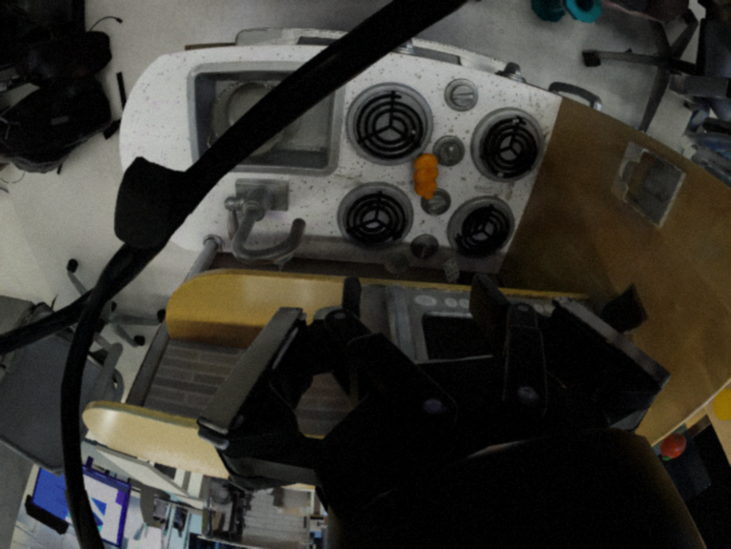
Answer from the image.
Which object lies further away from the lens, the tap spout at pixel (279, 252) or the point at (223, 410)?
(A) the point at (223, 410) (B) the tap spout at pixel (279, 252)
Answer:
(B)
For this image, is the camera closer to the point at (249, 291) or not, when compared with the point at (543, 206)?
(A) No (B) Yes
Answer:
(B)
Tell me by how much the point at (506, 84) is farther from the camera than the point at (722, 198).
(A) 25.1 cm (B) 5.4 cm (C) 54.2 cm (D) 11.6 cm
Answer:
(A)
